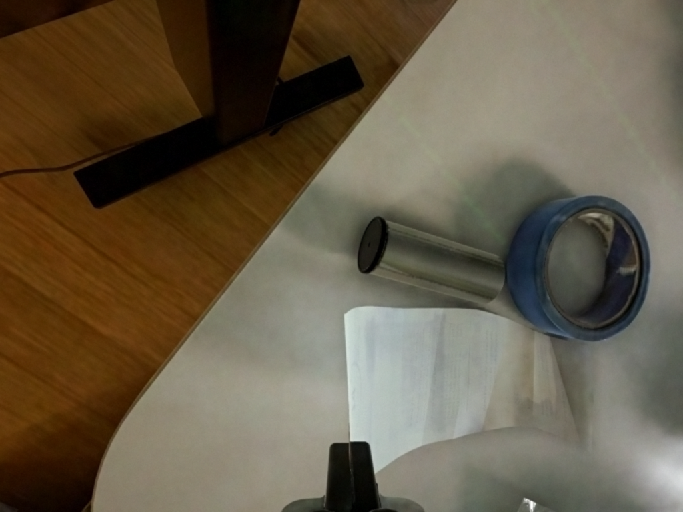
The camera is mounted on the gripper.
Work out how much farther point column 76, row 507 lies from the camera than the white paper strip at column 452, row 375 does. Give it in centimeters. About 58.4 cm further away.
Work out how much farther point column 486, row 209 lies from the camera than the silver cylindrical container at column 427, row 270 does. Give it in centimeters. About 4.6 cm further away.
What's the depth of point column 441, row 149 in this frame (centimeters)? Depth: 25.4 cm.
Estimate the camera's range to point column 437, row 209. Give it in centimeters. It's about 25.4 cm away.
What's the camera's distance to the blue tape ring at column 529, row 272 (centimeters)? The camera is 24.7 cm from the blue tape ring at column 529, row 272.
How far back from the lens is point column 579, row 317 (centimeters)? Looks like 27.7 cm.
